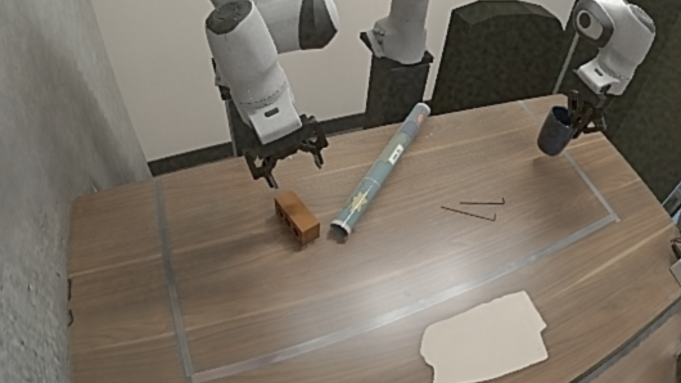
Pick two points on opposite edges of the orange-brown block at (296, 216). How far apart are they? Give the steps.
Real span: about 11.1 cm
Endpoints: (279, 195), (314, 239)
Apparent span = sqrt((314 - 279)^2 + (239 - 195)^2) = 56 px
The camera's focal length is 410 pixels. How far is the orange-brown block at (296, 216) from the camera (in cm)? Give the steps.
Distance = focal length * real span / apparent span = 410 * 11.1 / 56 = 81.3 cm
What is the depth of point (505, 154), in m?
0.993
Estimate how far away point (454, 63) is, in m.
2.040
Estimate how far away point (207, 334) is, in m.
0.687
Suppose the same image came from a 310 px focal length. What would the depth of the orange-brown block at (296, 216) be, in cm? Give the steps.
Distance = focal length * real span / apparent span = 310 * 11.1 / 56 = 61.4 cm
